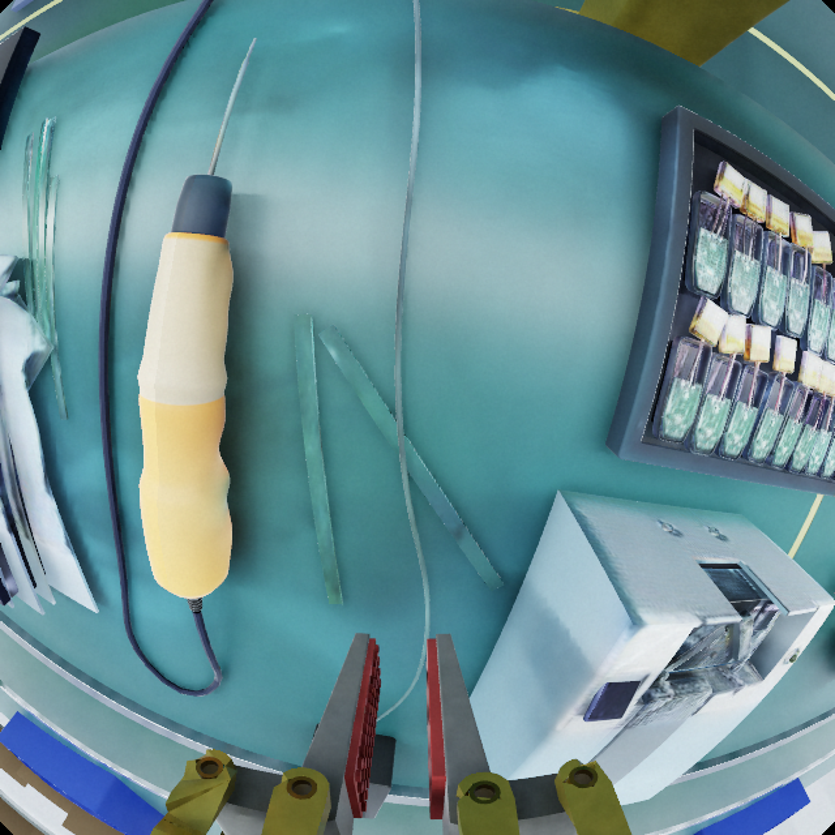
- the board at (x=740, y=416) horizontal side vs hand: right
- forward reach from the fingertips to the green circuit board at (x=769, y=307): 0.028 m
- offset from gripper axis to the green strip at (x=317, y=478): left by 0.042 m; up by 0.047 m
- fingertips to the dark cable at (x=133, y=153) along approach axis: 0.040 m
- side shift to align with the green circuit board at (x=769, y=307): right by 0.168 m
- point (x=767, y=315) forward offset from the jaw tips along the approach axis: 0.029 m
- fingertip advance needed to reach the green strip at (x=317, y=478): 0.073 m
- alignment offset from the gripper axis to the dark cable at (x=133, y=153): left by 0.139 m; up by 0.212 m
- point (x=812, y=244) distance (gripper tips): 0.264 m
